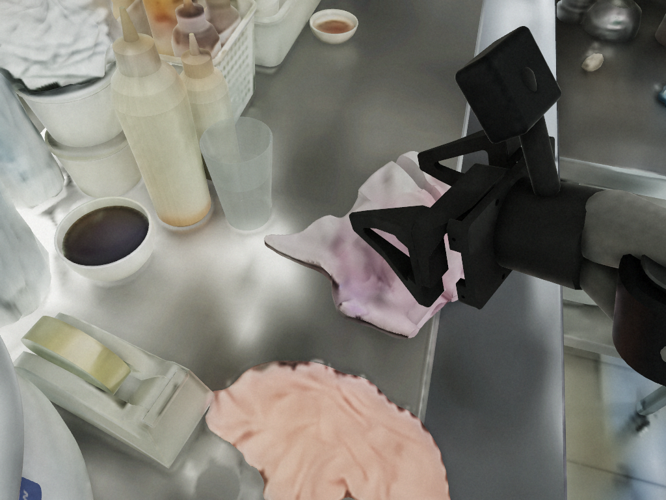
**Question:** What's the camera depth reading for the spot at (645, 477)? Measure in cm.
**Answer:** 124.5 centimeters

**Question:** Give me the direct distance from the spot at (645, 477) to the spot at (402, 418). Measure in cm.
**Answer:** 110.6 centimeters

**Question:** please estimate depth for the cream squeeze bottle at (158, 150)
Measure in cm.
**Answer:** 54.5 centimeters

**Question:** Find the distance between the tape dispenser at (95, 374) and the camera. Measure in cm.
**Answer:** 43.5 centimeters

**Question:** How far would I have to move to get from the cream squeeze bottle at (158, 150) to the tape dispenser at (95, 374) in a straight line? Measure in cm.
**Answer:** 24.5 centimeters

